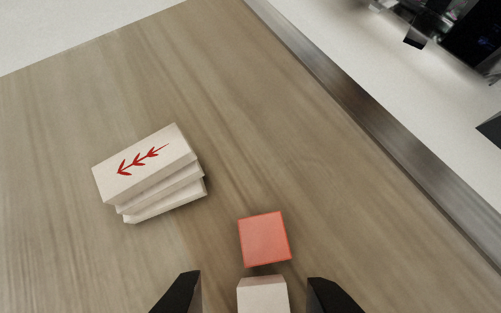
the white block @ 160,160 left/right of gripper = left
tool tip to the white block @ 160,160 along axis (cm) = 3.4
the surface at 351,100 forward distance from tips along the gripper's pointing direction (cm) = 9.2
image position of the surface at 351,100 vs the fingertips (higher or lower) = higher
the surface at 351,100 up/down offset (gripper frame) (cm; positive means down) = -11.3
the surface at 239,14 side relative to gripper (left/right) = left
